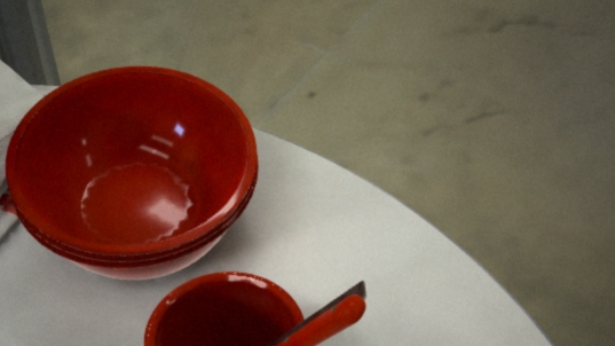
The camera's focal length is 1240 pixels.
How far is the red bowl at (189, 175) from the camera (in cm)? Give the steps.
Real size ~ 16.2 cm
Opposite edges: (6, 160), (256, 160)
Size in the image = 256 - 6 = 250 px
Distance from the camera = focal length * real size / size in the image = 1240 * 16.2 / 250 = 80.4 cm
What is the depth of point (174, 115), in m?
0.869
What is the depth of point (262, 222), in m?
0.863
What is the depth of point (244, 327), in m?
0.761
